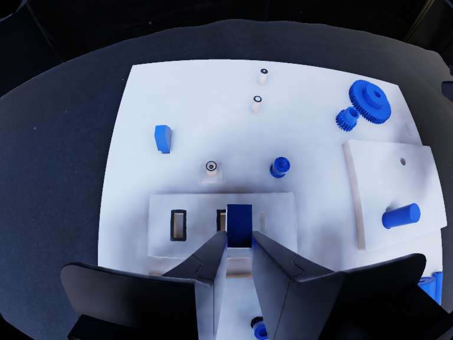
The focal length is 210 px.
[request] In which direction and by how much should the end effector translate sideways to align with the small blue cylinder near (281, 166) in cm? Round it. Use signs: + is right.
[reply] 4
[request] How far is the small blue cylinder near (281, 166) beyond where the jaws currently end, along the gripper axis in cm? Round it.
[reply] 7
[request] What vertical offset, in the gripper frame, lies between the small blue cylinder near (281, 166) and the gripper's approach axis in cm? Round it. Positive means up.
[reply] 3
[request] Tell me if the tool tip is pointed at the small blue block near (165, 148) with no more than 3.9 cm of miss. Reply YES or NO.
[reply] NO.
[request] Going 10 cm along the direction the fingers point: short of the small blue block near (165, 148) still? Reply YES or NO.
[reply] NO.
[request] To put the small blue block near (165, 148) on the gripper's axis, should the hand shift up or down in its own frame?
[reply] up
